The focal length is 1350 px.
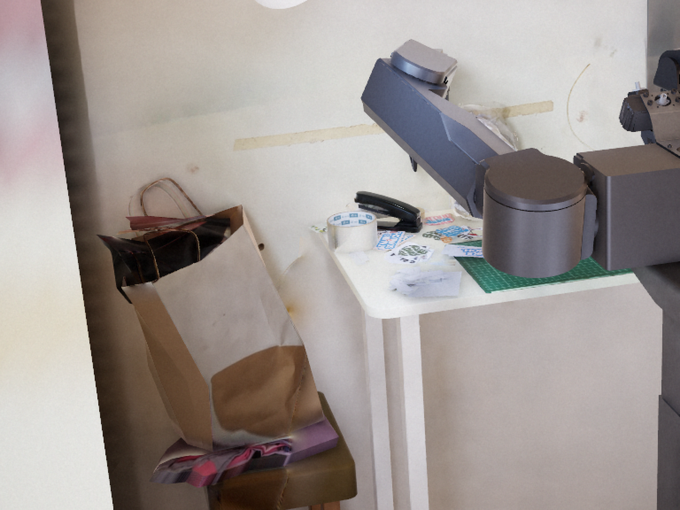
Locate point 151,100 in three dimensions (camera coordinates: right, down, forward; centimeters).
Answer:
(-30.7, -25.2, 220.2)

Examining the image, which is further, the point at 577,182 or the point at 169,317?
the point at 169,317

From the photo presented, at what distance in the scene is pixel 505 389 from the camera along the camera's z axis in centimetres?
251.1

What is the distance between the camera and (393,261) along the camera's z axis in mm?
2123

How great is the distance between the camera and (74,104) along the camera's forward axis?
2.179 meters

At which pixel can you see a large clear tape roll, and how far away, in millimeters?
(346, 227), 2158 millimeters

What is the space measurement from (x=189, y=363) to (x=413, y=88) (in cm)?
58.0

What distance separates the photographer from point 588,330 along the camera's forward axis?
8.222ft

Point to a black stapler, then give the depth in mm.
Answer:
(407,222), 2248 mm

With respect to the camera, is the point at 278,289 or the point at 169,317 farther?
the point at 278,289

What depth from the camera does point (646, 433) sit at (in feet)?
8.550

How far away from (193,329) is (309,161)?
0.396m

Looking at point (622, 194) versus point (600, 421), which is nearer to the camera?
point (622, 194)

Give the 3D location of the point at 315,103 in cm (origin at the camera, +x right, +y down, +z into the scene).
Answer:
(-4.1, -25.4, 225.9)

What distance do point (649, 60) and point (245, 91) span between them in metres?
0.709

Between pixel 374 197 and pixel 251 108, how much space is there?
0.831 ft

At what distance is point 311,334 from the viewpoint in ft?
7.858

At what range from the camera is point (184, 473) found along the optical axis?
212.3cm

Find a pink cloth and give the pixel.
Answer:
(182, 470)

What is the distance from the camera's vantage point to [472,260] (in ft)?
6.896
